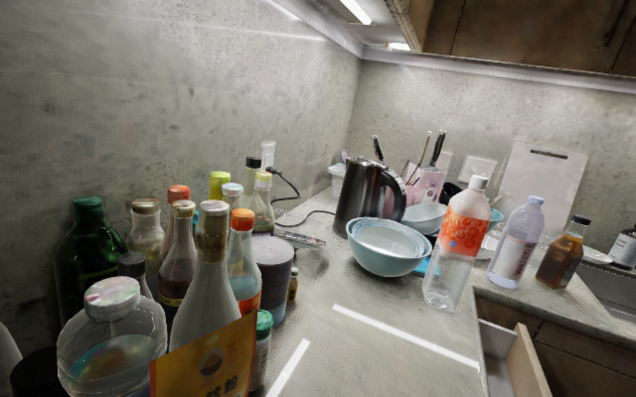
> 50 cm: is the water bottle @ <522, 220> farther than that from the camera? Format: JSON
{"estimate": true}
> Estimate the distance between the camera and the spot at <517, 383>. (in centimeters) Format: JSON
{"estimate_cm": 63.2}
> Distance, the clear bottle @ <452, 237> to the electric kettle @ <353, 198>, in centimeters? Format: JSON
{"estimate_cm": 33.3}
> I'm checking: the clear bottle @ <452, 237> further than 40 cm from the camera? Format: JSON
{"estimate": true}
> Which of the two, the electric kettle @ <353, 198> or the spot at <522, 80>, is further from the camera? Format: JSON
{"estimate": "spot at <522, 80>"}
